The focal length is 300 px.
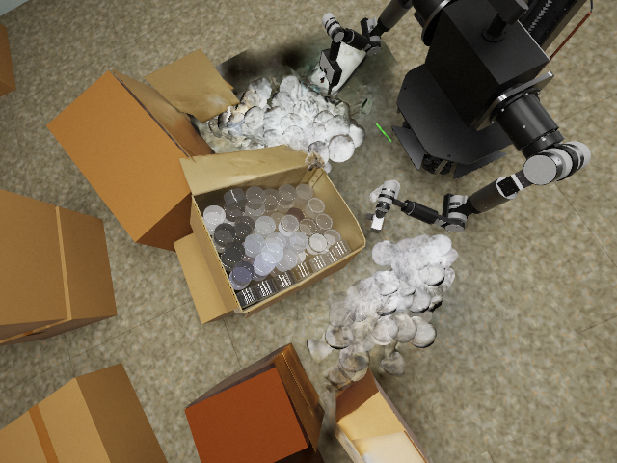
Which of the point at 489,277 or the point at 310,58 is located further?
the point at 310,58

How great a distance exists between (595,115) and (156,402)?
2723 millimetres

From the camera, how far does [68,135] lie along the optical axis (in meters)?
1.467

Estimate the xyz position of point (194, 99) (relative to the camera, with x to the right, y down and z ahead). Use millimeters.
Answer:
(-648, -745, 1701)

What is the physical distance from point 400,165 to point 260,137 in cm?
77.4

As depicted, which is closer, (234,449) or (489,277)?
(234,449)

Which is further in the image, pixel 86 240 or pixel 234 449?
pixel 86 240

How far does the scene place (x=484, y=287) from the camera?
4.922ft

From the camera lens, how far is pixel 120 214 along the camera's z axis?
1348 millimetres

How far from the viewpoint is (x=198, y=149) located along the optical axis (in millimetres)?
1498

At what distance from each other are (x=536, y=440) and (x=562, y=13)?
64.38 inches

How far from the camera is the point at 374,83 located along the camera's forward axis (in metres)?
1.786

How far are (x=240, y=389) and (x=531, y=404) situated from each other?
1.288m

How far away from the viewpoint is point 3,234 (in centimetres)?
125.6

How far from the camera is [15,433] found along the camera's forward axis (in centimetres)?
134.9

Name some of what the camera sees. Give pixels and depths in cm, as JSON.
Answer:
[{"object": "carton", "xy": [281, 408], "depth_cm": 116.3}, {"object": "open brown cardboard box", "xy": [334, 204], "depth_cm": 151.5}]

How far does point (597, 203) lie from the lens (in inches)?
59.49

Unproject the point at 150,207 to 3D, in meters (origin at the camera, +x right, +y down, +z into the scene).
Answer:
(-0.704, -0.106, 1.335)
